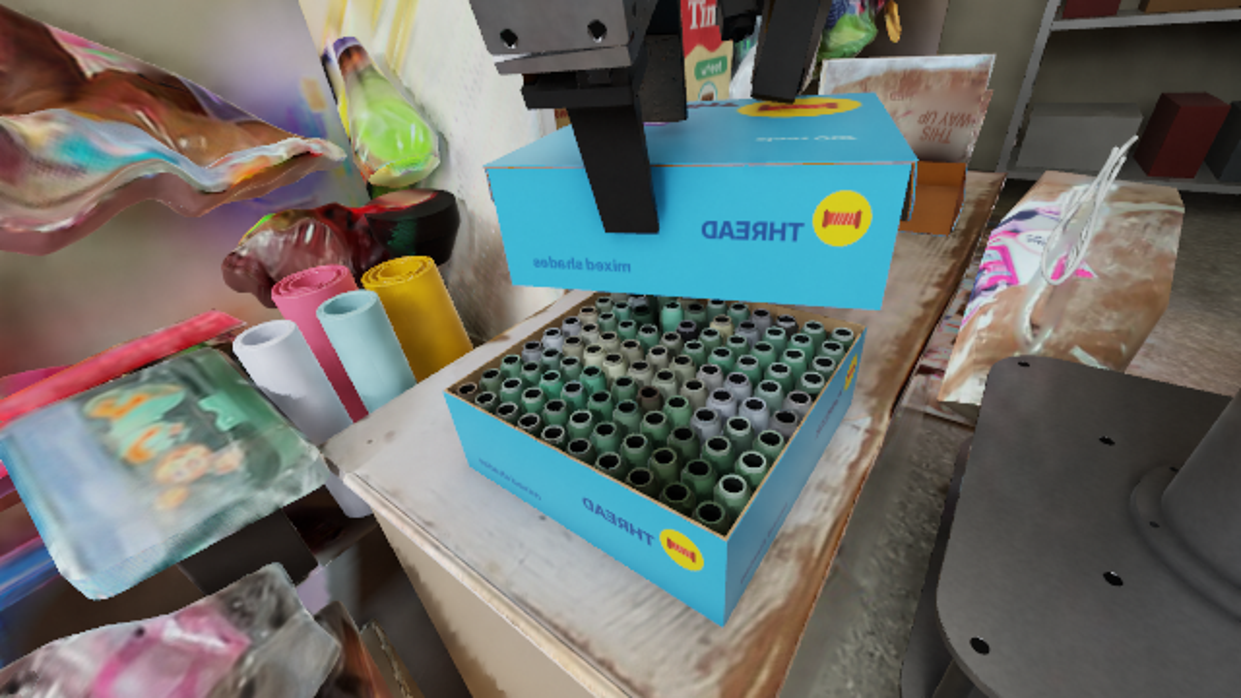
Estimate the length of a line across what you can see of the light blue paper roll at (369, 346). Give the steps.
Real size ≈ 9.2 cm
Opposite edges: (341, 294), (396, 397)
Apparent size = √((396 − 341)² + (397 − 294)²) = 117 px
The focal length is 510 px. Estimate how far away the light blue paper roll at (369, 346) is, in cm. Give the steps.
Depth = focal length × real size ÷ apparent size = 510 × 9.2 ÷ 117 = 40.1 cm
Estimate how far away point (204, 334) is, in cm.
38.0
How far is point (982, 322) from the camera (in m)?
0.852
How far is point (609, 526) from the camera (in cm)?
25.2
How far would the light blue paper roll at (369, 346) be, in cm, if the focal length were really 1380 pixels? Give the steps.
Depth = focal length × real size ÷ apparent size = 1380 × 9.2 ÷ 117 = 108.5 cm
